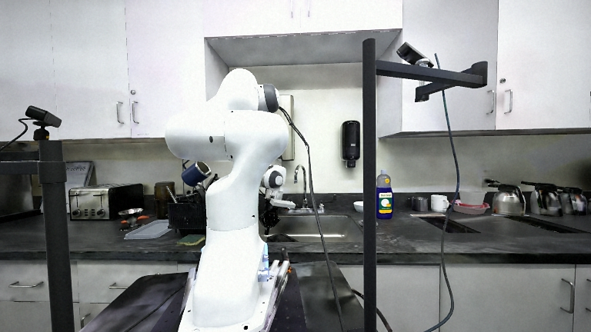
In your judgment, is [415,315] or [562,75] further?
[562,75]

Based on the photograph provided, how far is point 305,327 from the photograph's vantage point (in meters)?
0.394

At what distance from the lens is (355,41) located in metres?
1.037

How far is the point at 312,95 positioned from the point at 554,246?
126.1 centimetres

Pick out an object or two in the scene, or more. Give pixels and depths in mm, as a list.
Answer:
- wall cupboard door [103, 23]: 1003 mm
- cutlery caddy [195, 223]: 826 mm
- steel coffee pot [549, 205]: 1072 mm

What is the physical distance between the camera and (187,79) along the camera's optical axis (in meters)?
0.997

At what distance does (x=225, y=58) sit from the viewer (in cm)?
118.7

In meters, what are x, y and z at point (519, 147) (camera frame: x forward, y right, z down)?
(1.254, 1.412, -0.114)

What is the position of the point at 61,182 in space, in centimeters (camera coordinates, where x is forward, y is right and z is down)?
(32.9, -38.8, 2.7)

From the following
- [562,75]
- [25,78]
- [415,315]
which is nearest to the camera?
[415,315]

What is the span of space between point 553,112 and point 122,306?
177.7 centimetres

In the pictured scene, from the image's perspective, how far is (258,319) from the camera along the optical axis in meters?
0.339

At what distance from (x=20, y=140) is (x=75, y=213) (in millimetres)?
463

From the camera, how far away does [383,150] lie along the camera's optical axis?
4.233 feet

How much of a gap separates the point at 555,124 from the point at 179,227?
5.769 feet

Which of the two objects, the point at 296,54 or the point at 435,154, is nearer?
the point at 296,54

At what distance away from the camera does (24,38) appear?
102.4 cm

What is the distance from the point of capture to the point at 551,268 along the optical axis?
687mm
